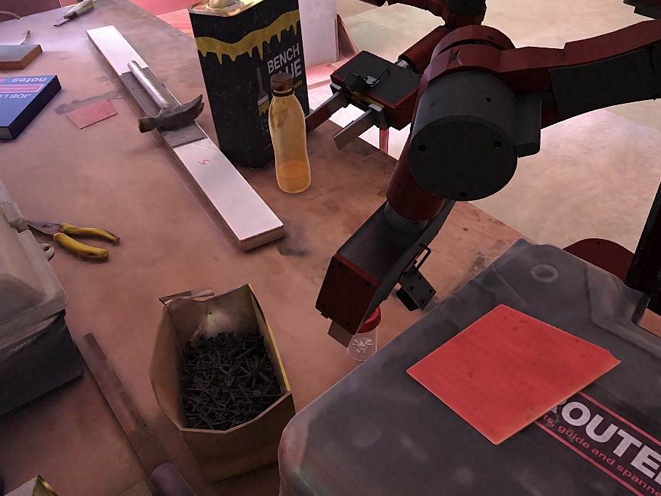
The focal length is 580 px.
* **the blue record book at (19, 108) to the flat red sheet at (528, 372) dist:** 108 centimeters.
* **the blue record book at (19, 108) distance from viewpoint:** 111 centimeters.
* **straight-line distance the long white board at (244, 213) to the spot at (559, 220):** 161 centimeters.
